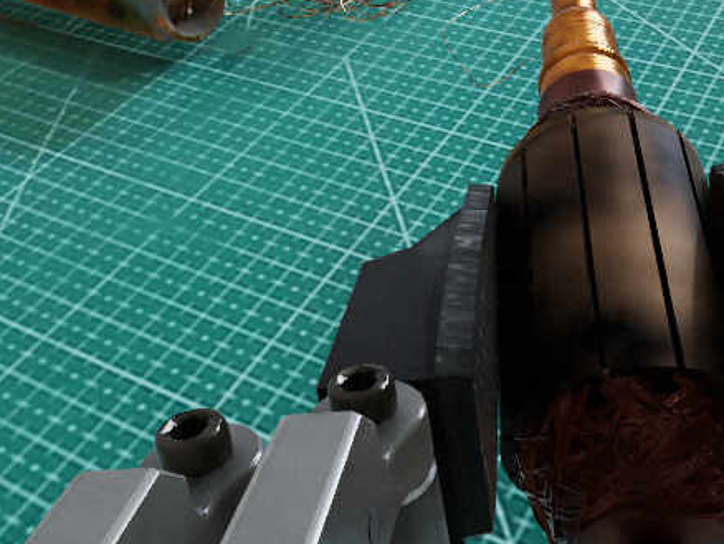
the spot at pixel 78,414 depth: 206 mm
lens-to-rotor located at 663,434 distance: 91 mm
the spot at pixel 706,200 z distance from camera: 117 mm
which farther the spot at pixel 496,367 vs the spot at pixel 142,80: the spot at pixel 142,80
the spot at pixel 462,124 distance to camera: 248 mm
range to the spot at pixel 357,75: 275 mm
